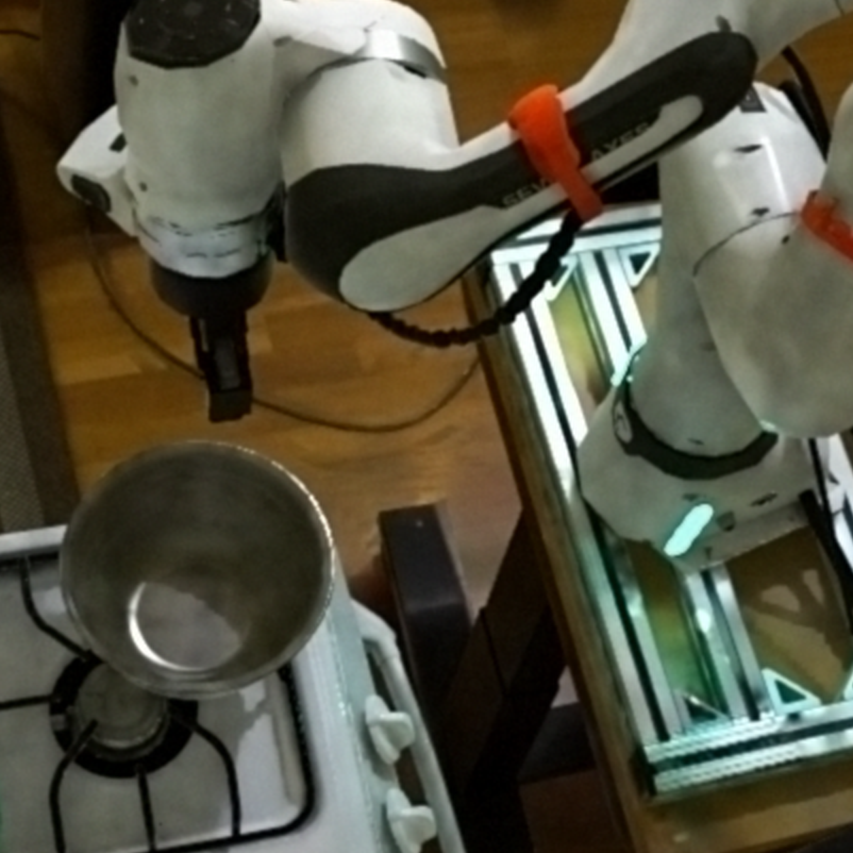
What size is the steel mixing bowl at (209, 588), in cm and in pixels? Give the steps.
Physical span ≈ 17.7 cm
Edges: (103, 661), (291, 473)
Apparent span = sqrt((291 - 103)^2 + (661 - 473)^2) = 266 px
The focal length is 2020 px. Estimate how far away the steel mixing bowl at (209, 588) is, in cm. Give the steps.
Distance = focal length * physical span / apparent span = 2020 * 17.7 / 266 = 134.4 cm
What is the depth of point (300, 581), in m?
1.388
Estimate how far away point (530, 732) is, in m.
2.054
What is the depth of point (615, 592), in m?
1.589
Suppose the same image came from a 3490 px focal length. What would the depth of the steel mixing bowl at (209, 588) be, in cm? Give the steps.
Distance = focal length * physical span / apparent span = 3490 * 17.7 / 266 = 232.2 cm
